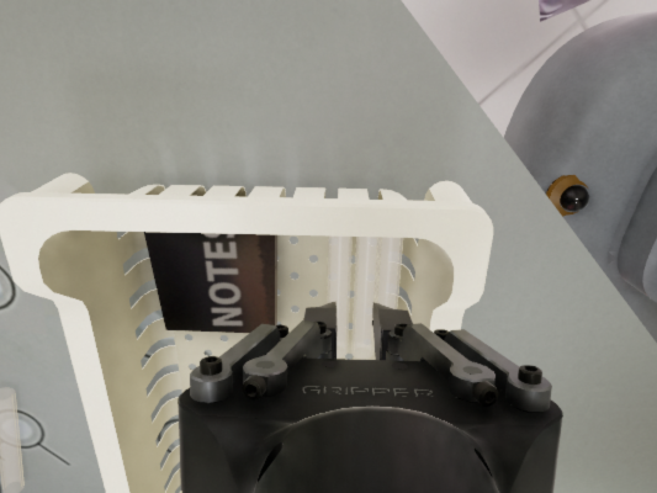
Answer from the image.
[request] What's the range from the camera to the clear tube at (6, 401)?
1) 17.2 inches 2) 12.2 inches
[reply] 2) 12.2 inches
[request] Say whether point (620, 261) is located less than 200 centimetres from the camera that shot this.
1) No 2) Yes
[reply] 2) Yes
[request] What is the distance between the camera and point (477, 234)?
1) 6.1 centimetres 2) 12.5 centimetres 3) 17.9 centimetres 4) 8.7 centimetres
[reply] 3) 17.9 centimetres
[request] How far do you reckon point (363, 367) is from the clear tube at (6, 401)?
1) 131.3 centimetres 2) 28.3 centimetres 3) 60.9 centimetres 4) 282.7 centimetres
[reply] 2) 28.3 centimetres
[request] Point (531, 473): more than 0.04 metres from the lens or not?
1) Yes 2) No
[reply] 1) Yes
